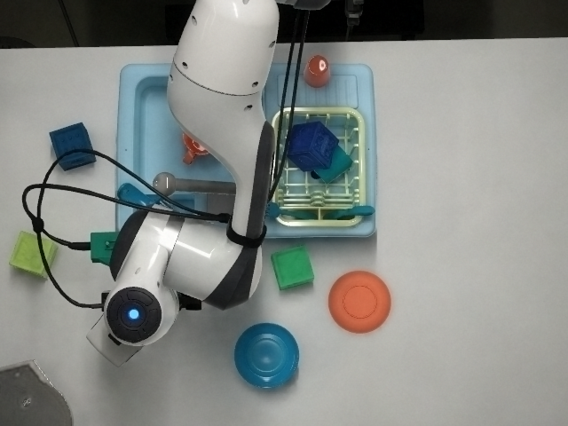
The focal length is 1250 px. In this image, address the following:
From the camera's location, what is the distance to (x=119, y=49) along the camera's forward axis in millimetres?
2016

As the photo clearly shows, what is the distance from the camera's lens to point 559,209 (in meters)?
1.982

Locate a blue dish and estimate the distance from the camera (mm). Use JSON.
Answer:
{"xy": [262, 352], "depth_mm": 1897}

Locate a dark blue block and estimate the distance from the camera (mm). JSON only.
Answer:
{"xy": [303, 141], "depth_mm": 1892}

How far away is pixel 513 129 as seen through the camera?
2.002 m

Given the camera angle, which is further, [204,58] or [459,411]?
[459,411]

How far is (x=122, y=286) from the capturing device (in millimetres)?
1516

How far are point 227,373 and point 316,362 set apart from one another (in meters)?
0.138

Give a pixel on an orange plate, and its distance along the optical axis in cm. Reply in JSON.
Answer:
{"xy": [363, 296], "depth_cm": 194.8}

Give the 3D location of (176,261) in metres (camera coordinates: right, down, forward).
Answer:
(-0.133, 0.060, 1.547)

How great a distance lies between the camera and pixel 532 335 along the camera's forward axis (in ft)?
6.399

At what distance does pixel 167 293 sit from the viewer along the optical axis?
5.150 feet

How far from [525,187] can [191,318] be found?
56.7cm

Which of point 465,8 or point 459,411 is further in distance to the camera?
point 465,8

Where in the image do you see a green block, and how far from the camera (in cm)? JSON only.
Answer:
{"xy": [295, 274], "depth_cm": 190.8}

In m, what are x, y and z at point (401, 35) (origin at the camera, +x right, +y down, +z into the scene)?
(0.248, -0.373, 2.645)

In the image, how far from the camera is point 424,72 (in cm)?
201.5

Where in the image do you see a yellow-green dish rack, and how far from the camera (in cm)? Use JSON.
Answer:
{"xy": [324, 209], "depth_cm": 191.8}

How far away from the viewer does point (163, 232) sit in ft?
5.080

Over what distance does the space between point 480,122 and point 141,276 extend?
71.8cm

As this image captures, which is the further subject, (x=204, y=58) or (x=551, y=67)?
(x=551, y=67)

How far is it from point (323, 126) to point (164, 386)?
46.8cm
